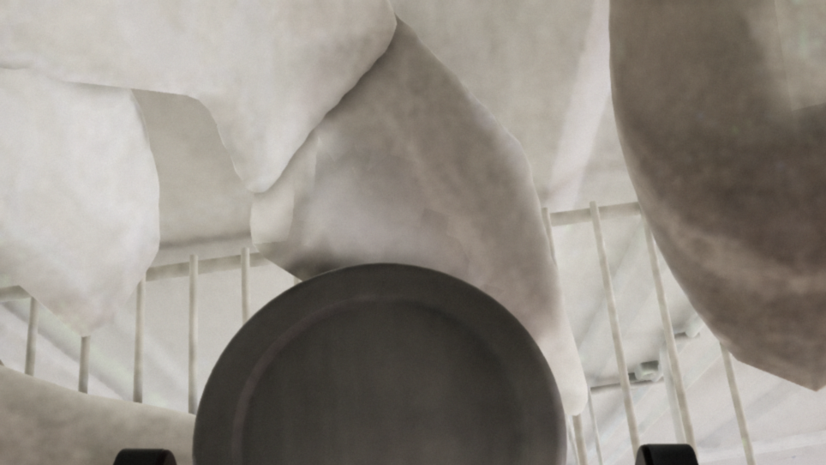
(1) Need the left-right offset of the spot at pixel x=538, y=24 wrt the fingertips.
Solution: Around 0.024 metres right.
(2) Need the left-right offset of the spot at pixel x=42, y=418 wrt the fingertips.
Solution: Around 0.063 metres left.
(3) Need the left-right offset of the spot at pixel x=612, y=42 wrt the fingertips.
Solution: Around 0.027 metres right.
(4) if the hand moves 0.2 metres straight ahead, does it still fall short of the spot at pixel x=538, y=24
Answer yes or no.
Solution: No
(5) Could you estimate how far the spot at pixel x=42, y=418 is from the camera?
Solution: Maybe 0.146 metres.
(6) What's the forward offset of the spot at pixel x=612, y=42 from the fingertips along the tool axis?
Solution: Looks like 0.020 metres.
